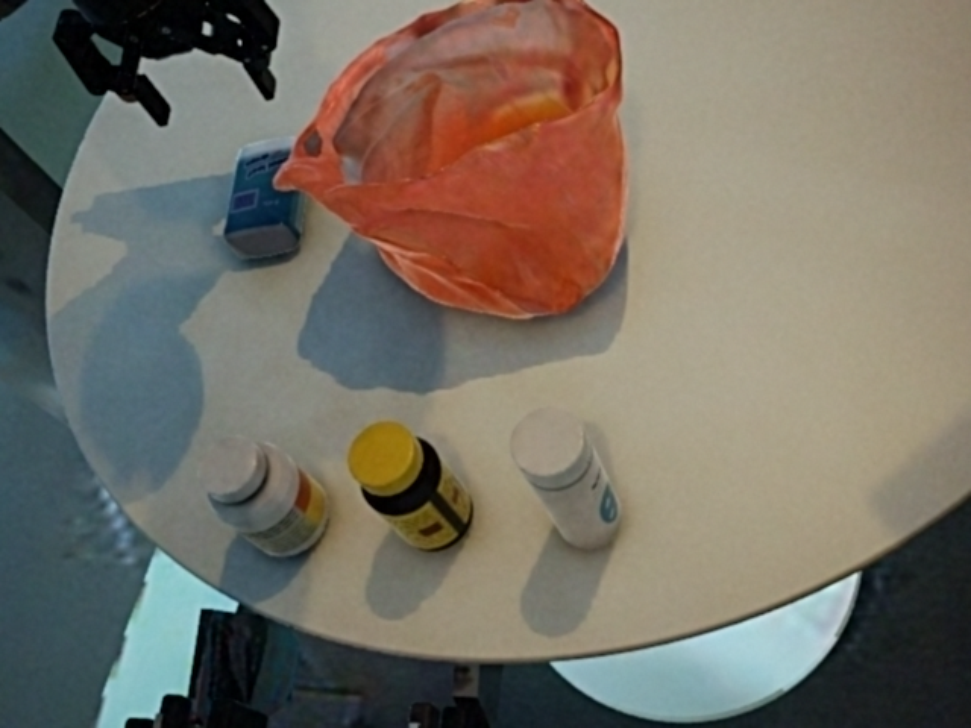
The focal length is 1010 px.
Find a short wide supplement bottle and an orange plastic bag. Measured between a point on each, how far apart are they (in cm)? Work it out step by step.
Short wide supplement bottle: at (282, 492), depth ≈ 63.5 cm
Orange plastic bag: at (493, 143), depth ≈ 59.9 cm
Difference across the image ≈ 24.9 cm
Depth difference = 63.5 - 59.9 = 3.6 cm
Total distance = √(difference across the image² + depth difference²) = √(24.9² + 3.6²) = 25.2 cm
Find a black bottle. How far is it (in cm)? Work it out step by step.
Position in the image: (440, 511)
Edges: (392, 527), (454, 474)
Span in pixels = √((454 - 392)² + (527 - 474)²) = 82 px
True span ≈ 5.0 cm
Depth = focal length × true span / span in pixels = 1010 × 5.0 / 82 = 61.6 cm
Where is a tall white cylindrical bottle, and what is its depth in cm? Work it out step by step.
Position in the image: (574, 510)
Edges: (551, 518), (611, 485)
Span in pixels = √((611 - 551)² + (518 - 485)²) = 68 px
True span ≈ 4.0 cm
Depth = focal length × true span / span in pixels = 1010 × 4.0 / 68 = 59.4 cm
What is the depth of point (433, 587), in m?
0.646
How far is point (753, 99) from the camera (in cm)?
76.6
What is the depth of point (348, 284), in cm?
79.2
